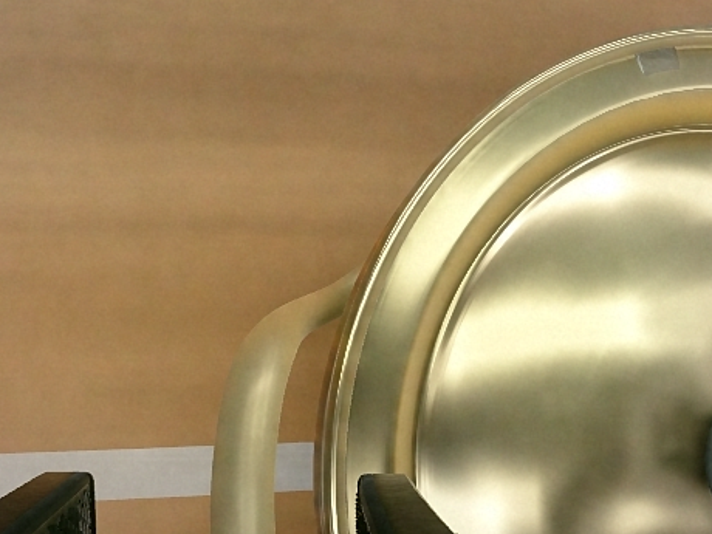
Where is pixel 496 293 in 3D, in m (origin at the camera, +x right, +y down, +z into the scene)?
(0.026, 0.005, 0.168)

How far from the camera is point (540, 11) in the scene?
25.4 cm

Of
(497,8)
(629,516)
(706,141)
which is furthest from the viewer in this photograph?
(497,8)

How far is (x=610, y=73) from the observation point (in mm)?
173

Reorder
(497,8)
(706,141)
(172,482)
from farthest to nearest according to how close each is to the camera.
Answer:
(497,8) → (172,482) → (706,141)

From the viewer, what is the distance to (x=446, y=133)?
0.243 m

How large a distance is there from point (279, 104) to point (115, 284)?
0.200 feet

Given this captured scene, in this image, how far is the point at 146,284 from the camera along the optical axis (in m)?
0.221

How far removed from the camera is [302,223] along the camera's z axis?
232 millimetres

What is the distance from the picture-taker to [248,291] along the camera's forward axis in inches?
8.92

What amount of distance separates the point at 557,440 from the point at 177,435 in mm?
98

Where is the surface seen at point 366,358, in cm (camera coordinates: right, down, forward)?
(0.2, 1.6, 15.6)

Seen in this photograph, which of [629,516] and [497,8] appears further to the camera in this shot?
[497,8]

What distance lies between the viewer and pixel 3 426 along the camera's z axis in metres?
0.210

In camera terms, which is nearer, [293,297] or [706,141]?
[706,141]

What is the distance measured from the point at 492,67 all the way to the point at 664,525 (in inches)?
5.24

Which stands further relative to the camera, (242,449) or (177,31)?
(177,31)

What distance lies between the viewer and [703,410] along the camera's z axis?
16.5cm

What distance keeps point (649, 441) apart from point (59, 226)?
0.461 ft

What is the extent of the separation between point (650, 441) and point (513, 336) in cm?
3.1

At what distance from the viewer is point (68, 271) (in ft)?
0.712

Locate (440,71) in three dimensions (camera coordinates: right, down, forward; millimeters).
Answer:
(23, -52, 245)
